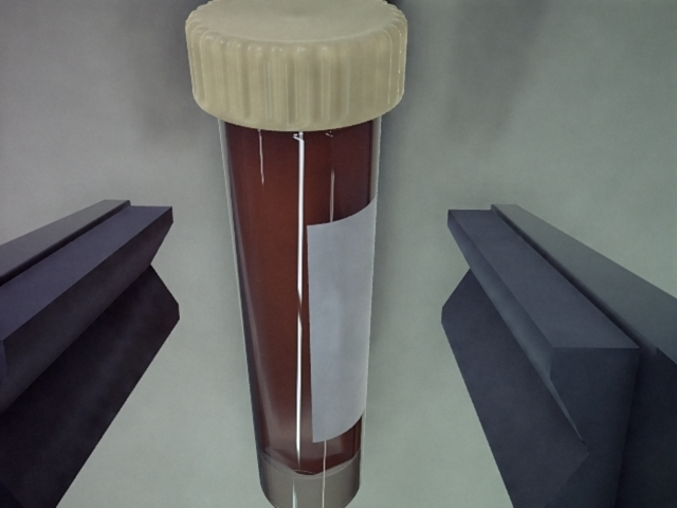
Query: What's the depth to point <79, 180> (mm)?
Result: 131 millimetres
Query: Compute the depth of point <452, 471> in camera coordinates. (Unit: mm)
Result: 185 millimetres
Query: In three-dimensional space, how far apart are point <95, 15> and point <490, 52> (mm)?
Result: 73 millimetres
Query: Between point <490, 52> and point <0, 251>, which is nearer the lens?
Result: Point <0, 251>
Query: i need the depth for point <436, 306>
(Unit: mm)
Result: 149 millimetres
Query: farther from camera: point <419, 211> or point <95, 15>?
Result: Point <419, 211>
